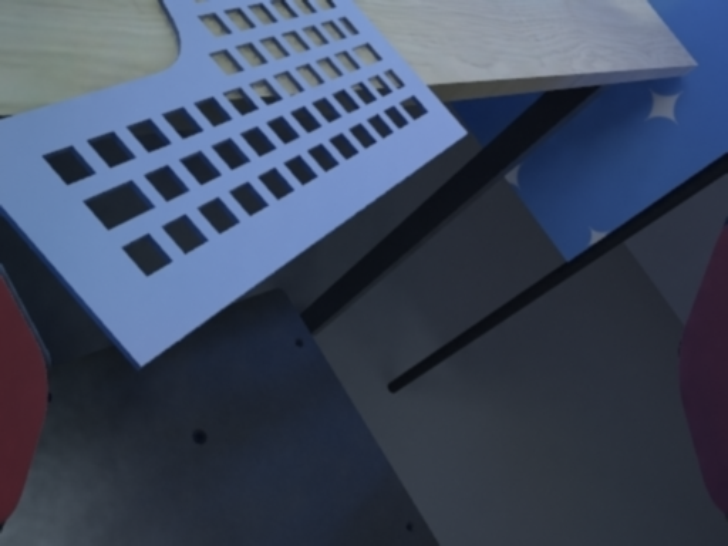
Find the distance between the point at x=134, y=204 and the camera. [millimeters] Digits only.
1190
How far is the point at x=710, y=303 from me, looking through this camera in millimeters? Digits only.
96
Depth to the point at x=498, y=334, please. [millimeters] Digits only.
1612
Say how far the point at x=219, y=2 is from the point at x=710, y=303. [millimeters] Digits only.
277
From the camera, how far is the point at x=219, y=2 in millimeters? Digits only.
317
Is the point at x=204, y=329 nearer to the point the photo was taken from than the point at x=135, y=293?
no
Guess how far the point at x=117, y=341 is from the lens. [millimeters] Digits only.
201
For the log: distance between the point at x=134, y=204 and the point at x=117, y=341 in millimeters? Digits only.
1046
